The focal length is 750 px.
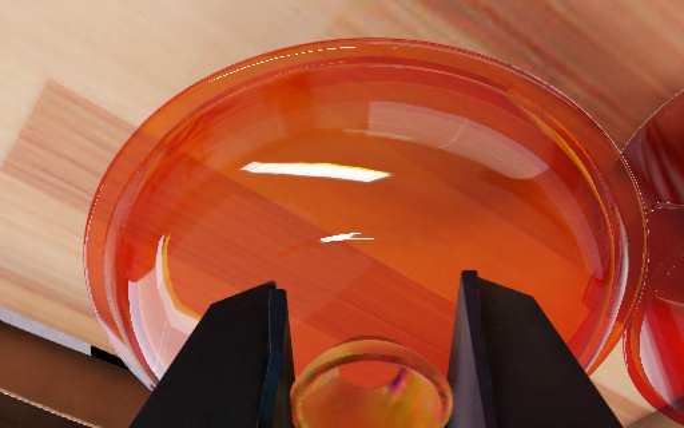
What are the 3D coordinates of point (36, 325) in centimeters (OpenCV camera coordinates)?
(-41.0, 15.0, 101.1)

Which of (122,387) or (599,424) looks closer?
(599,424)

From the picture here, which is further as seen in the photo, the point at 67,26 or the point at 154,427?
the point at 67,26

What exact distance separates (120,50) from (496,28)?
0.248 ft

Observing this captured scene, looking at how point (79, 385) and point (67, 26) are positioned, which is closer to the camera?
point (67, 26)

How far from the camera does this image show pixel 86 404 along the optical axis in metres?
0.201

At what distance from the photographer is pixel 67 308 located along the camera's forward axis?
0.203m

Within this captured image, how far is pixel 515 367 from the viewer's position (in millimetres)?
85

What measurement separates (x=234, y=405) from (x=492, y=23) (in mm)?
99

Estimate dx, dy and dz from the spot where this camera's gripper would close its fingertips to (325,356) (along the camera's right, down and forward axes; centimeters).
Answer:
(-0.6, 0.0, -0.7)

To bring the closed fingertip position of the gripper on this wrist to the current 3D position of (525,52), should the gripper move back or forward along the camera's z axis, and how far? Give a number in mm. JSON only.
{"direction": "forward", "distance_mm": 48}

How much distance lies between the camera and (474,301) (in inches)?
3.63

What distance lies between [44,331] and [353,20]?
3.211 feet

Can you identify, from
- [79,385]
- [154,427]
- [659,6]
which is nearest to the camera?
[154,427]

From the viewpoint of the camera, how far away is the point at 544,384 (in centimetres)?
8.2

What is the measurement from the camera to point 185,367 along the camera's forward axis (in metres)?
0.085

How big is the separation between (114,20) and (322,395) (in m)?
0.088

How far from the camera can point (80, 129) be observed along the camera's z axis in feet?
0.543

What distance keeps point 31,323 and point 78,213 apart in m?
0.910

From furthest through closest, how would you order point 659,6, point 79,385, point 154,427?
point 79,385 > point 659,6 > point 154,427

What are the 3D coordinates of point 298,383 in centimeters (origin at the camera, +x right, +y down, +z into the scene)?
(-0.6, 2.2, 9.8)

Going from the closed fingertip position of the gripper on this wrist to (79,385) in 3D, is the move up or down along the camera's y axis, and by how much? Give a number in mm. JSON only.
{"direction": "down", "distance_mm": 28}

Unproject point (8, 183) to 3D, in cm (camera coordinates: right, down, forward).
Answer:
(-7.8, -0.7, 17.6)

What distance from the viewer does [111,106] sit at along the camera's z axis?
16.2 centimetres

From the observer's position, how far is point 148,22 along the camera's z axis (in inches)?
5.86

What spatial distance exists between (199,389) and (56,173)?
0.358 feet

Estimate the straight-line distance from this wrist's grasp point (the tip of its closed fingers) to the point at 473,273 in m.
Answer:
0.018
